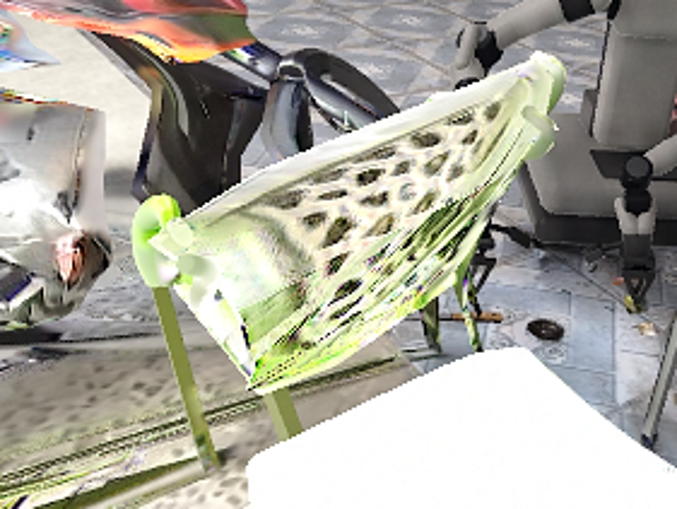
Input: What's the depth to the point at (613, 189)? I need it in cm. No need to be exact. Number only.
Output: 179
Input: From this vantage point, how far off is the point at (562, 177)? I need it in cm. No need to be exact. Number only.
Output: 181
Input: depth of the point at (593, 225)
I need it in cm. No need to be exact. Number only.
Output: 183
Input: I need to know if the point at (487, 51) is closer than 300cm to the camera. Write 1 for yes and 0 for no.
Output: 1
